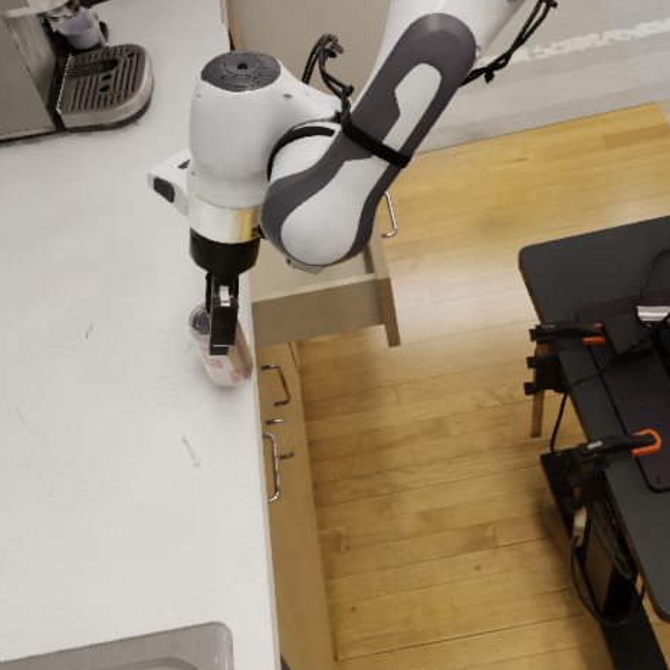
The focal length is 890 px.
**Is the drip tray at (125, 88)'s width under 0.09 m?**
No.

